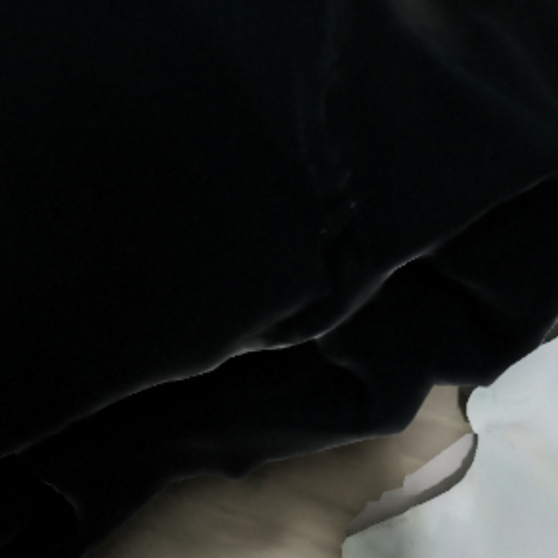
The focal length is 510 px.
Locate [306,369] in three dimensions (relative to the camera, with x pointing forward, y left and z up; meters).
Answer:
(0.153, -0.010, -0.025)

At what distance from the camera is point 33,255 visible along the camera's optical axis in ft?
0.444

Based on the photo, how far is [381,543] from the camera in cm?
17.0

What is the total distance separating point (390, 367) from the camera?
0.152 metres

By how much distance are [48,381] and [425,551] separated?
120 mm

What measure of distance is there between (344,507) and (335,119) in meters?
0.130

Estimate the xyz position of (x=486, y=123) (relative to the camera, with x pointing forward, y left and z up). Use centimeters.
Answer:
(12.1, -5.4, 4.1)

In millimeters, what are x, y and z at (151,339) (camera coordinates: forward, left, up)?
(132, 28, -13)

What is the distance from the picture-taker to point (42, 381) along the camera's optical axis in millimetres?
146

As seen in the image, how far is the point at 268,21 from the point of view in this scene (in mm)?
96

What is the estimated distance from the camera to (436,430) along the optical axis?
18.0cm

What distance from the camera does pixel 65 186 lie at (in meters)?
0.127

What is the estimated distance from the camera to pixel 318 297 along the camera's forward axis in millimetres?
124

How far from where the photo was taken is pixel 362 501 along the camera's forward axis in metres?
0.178
